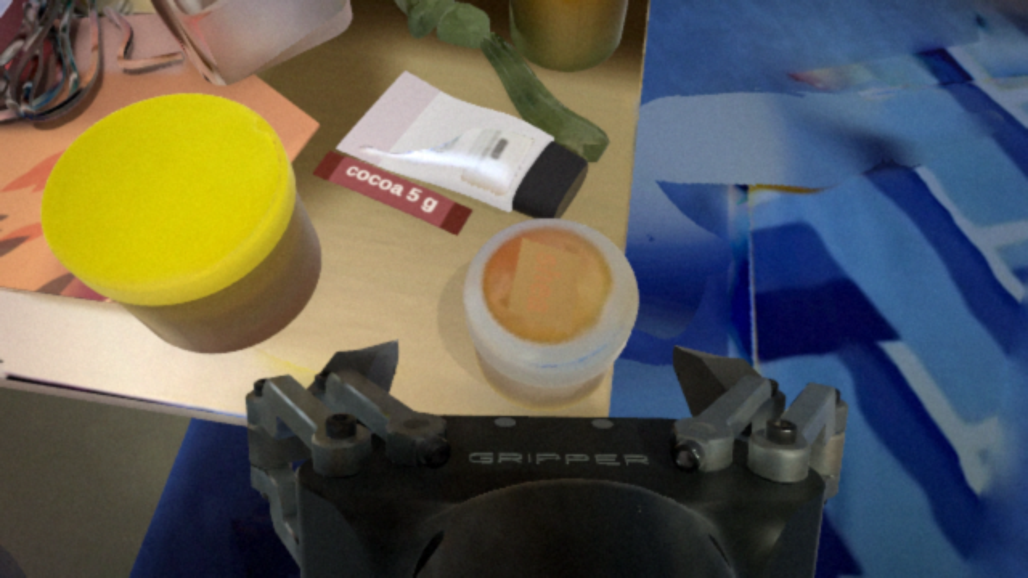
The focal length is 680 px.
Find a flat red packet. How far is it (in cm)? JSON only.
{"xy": [405, 199], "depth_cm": 34.7}
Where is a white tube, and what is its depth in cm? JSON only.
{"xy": [439, 124], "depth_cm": 37.0}
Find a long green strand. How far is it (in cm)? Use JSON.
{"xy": [545, 106], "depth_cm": 37.4}
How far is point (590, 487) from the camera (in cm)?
9.0
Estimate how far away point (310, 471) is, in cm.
11.9
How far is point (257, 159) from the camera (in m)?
0.274
